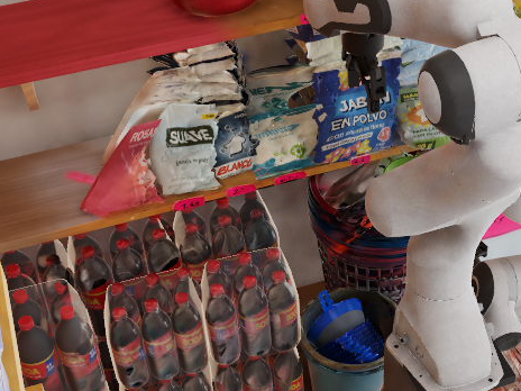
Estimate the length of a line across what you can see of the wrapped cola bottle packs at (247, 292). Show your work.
True size ≈ 25.2 cm
Endpoints: (240, 254), (260, 357)
Size in pixels = sqrt((260 - 240)^2 + (357 - 254)^2) = 105 px
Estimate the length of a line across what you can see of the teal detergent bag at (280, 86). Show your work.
True size ≈ 12.1 cm
Endpoints: (280, 65), (280, 121)
Size in pixels = 121 - 65 = 56 px
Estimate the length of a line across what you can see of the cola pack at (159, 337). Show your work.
True size ≈ 24.9 cm
Endpoints: (144, 276), (170, 379)
Size in pixels = sqrt((170 - 144)^2 + (379 - 276)^2) = 106 px
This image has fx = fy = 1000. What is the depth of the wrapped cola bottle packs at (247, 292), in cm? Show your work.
Depth = focal length * true size / size in pixels = 1000 * 25.2 / 105 = 240.0 cm
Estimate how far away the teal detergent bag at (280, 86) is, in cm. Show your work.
Depth = focal length * true size / size in pixels = 1000 * 12.1 / 56 = 216.1 cm
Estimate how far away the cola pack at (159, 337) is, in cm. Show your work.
Depth = focal length * true size / size in pixels = 1000 * 24.9 / 106 = 234.9 cm
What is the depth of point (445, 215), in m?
1.469
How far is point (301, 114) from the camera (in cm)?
212.6
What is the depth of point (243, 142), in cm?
212.9
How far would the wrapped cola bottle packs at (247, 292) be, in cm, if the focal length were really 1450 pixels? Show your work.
Depth = focal length * true size / size in pixels = 1450 * 25.2 / 105 = 348.0 cm
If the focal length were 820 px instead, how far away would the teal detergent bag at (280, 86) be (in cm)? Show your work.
Depth = focal length * true size / size in pixels = 820 * 12.1 / 56 = 177.2 cm
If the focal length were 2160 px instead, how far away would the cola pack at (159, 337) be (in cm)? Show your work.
Depth = focal length * true size / size in pixels = 2160 * 24.9 / 106 = 507.4 cm
